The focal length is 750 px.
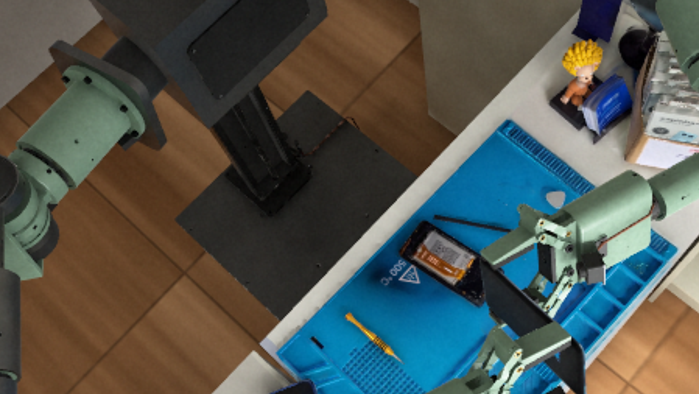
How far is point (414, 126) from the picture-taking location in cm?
248.8

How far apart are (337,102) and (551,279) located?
1846 millimetres

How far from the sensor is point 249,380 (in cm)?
118.6

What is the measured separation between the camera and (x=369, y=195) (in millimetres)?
2017

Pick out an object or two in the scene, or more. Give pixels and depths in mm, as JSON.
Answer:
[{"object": "black phone back cover", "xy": [523, 309], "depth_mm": 706}, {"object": "open black phone", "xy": [432, 243], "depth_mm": 1218}]

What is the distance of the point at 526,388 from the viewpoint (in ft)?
3.668

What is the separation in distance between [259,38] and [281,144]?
0.786 meters

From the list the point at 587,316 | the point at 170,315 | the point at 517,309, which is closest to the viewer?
the point at 517,309

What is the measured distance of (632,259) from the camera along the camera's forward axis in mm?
1171

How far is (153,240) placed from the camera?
2.463 metres

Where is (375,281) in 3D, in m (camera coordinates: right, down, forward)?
(0.043, 0.137, 1.217)

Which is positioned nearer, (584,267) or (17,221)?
(584,267)

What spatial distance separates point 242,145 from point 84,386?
1.008m

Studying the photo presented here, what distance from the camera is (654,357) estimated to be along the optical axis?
209.6 centimetres

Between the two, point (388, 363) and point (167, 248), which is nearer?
point (388, 363)

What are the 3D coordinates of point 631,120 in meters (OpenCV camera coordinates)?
(0.471, -0.127, 1.241)

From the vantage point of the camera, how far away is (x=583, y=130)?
1271 millimetres

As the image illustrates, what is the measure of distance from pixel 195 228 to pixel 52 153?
109.2cm
